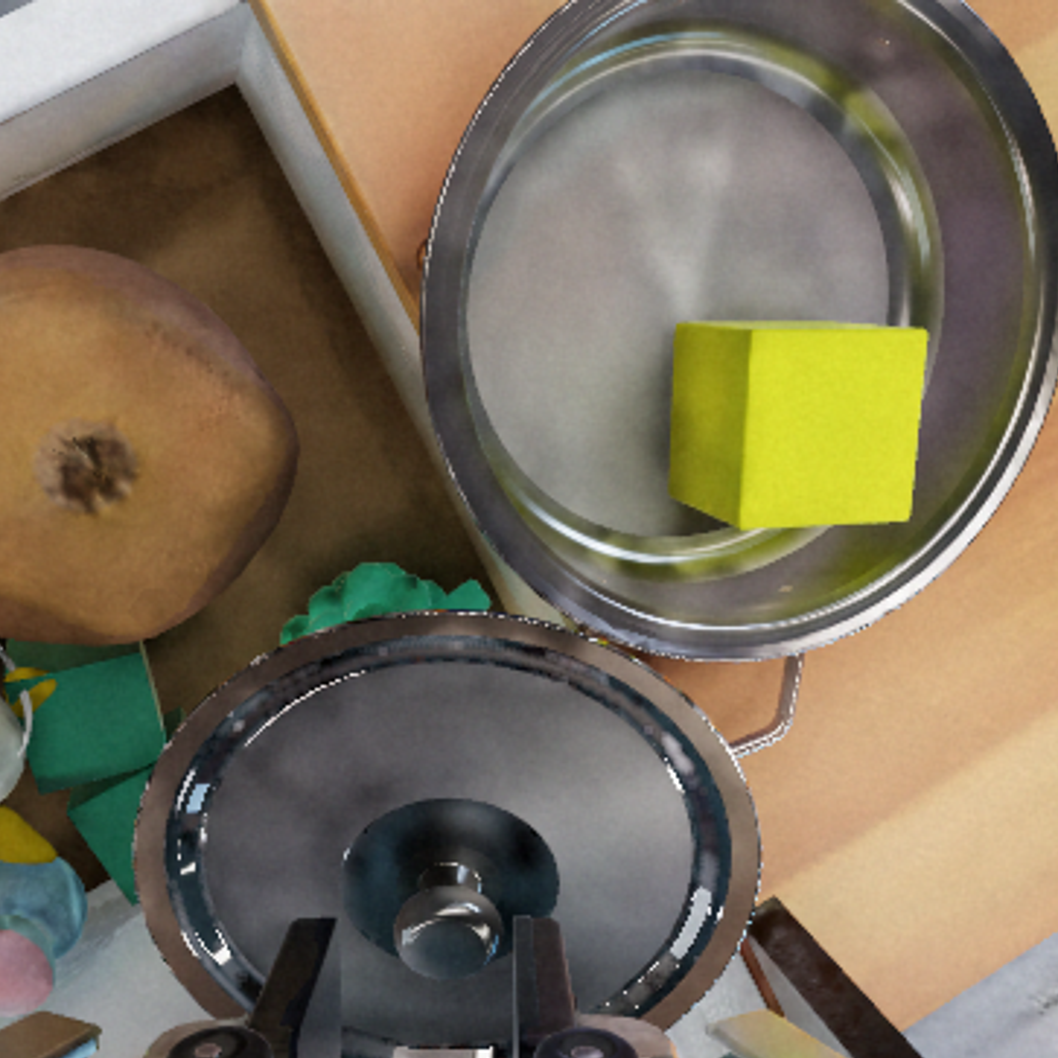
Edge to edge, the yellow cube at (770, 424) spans 3.8 centimetres.
